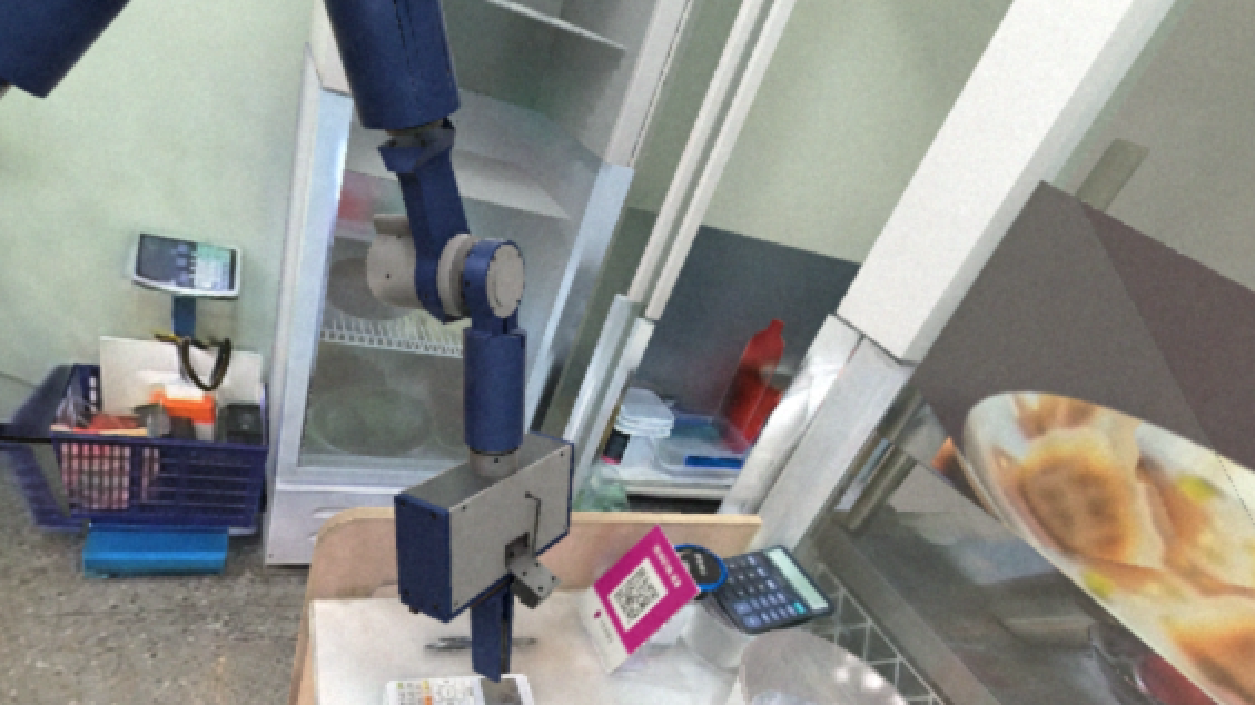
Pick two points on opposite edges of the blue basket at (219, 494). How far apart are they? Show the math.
Real size ≈ 46.2 cm
Opposite edges: (154, 522), (164, 336)
Size in pixels = √((164 - 154)² + (522 - 336)²) = 186 px
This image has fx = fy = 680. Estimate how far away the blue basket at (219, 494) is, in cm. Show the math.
Distance from the camera = focal length · real size / size in pixels = 680 · 46.2 / 186 = 168.9 cm
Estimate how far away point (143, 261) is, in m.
1.625
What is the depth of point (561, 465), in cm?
53.4
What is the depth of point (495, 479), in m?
0.474
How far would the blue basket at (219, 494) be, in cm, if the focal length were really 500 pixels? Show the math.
Distance from the camera = focal length · real size / size in pixels = 500 · 46.2 / 186 = 124.2 cm
